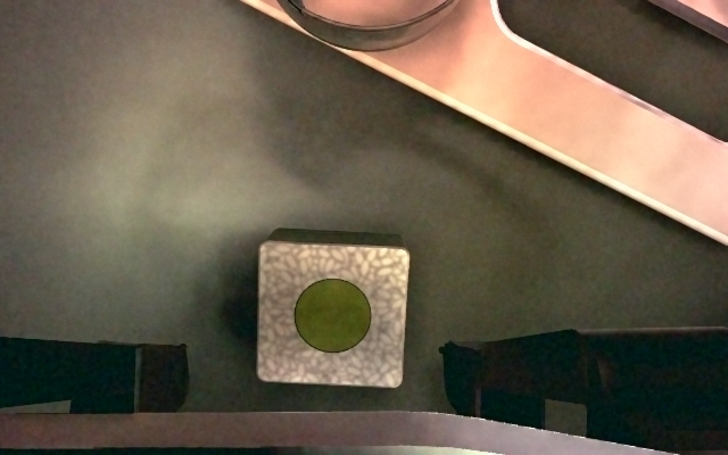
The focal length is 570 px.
(1) Gripper vs the spot at (158, 2) in the camera picture: move up or move down to point straight at it?
Solution: up
(2) The spot at (185, 174): lateral and vertical shift needed to align the TCP? In cm, please. Roughly is fine.
Solution: left by 4 / up by 5
(3) To aim at the spot at (430, 394), where should the TCP go, across and up or down? In cm, please. Roughly is fine.
Solution: right by 3 / down by 2
(4) The spot at (158, 2), relative to the gripper: left side or right side?
Solution: left
